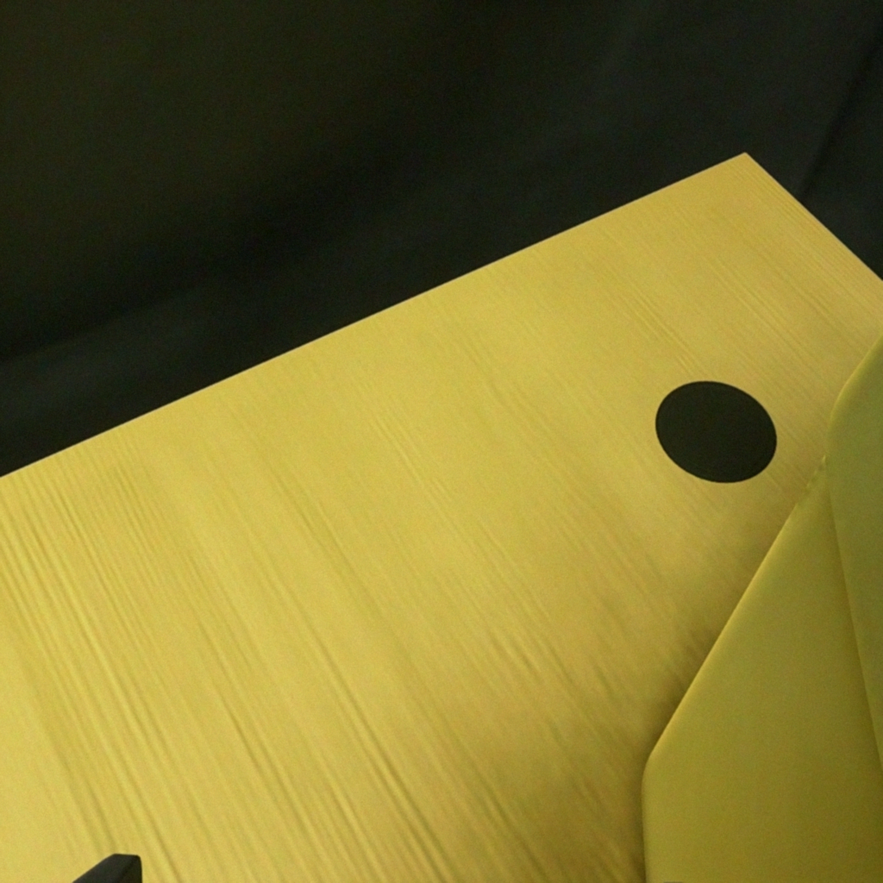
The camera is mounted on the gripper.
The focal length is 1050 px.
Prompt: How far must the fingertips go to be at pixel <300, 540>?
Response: 36.8 centimeters.

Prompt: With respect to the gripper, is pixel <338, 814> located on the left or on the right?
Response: Left.

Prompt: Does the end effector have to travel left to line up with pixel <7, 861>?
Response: Yes.

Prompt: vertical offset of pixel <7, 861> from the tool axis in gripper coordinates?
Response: Down by 19.3 centimeters.

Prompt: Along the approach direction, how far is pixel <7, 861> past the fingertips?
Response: 23.7 centimeters.

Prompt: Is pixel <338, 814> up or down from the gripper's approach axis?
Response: Down.

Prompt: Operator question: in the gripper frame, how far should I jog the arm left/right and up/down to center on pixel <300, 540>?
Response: Left by 5.9 centimeters; down by 11.0 centimeters.

